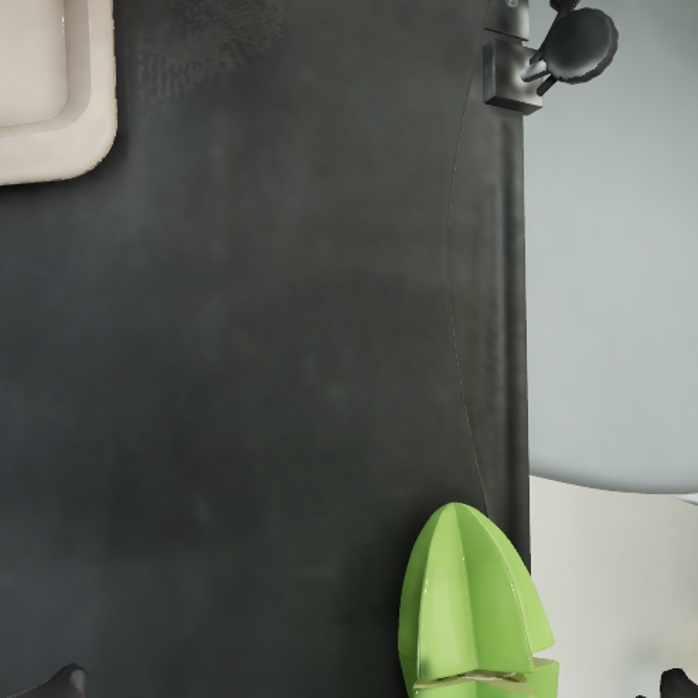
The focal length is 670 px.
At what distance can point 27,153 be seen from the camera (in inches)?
6.76

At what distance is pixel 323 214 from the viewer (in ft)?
0.73

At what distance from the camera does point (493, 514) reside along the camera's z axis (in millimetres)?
246

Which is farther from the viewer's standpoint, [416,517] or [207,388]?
[416,517]

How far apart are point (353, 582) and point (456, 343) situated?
0.296 ft

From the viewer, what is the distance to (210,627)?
0.20 m

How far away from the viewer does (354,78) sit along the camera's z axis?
0.23m

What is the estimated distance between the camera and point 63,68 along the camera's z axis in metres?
0.19

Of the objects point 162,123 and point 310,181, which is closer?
point 162,123

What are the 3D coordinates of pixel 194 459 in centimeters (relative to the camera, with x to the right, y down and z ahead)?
(-4.6, 3.3, 19.9)

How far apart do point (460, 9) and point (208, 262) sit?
0.14 metres

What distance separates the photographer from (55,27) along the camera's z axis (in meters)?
0.19

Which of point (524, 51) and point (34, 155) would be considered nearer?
point (34, 155)

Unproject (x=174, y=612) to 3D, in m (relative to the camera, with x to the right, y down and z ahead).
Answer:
(-0.051, 0.076, 0.193)

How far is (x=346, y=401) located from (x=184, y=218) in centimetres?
7.9

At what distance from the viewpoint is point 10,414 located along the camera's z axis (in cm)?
17.7

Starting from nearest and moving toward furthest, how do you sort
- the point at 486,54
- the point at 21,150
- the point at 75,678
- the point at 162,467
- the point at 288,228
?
the point at 75,678
the point at 21,150
the point at 162,467
the point at 288,228
the point at 486,54

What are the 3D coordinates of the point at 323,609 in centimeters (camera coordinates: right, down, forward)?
(-0.8, 8.2, 21.4)

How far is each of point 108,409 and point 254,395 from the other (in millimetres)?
44

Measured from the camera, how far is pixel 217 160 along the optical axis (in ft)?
0.68

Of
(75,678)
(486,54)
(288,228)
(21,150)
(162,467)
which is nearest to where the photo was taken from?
(75,678)

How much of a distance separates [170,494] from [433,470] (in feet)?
0.30
